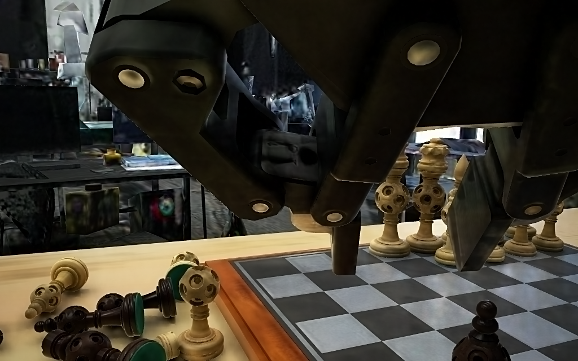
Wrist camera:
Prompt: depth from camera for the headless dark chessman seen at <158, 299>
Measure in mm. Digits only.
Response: 346

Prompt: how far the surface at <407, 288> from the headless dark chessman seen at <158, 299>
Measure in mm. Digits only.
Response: 187

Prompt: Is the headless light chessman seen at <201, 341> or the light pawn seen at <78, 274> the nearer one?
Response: headless light chessman

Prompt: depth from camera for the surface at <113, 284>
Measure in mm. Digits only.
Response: 417

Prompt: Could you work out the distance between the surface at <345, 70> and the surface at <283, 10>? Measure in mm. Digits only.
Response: 16

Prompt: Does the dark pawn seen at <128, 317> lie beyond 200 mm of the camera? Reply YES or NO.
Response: YES

